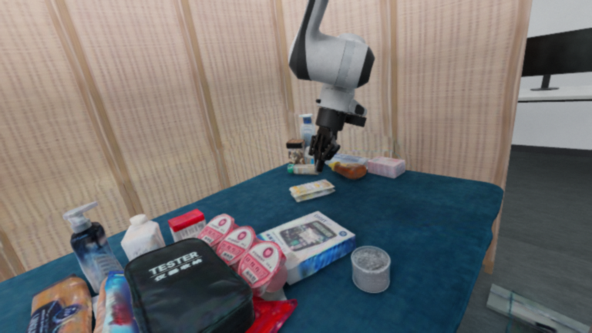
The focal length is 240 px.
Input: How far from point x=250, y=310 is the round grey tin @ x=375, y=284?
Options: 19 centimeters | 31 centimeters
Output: 19 centimeters
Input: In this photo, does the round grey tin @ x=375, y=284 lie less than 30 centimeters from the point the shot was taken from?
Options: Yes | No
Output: No
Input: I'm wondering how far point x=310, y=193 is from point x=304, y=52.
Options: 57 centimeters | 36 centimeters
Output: 36 centimeters
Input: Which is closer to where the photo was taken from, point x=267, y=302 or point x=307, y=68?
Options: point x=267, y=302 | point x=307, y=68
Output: point x=267, y=302
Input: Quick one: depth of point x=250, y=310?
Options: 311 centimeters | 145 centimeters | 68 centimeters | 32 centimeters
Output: 32 centimeters
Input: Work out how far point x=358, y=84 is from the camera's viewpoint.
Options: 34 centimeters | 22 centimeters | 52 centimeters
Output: 52 centimeters
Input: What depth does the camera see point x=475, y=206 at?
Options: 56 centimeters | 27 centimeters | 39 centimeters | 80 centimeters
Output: 56 centimeters
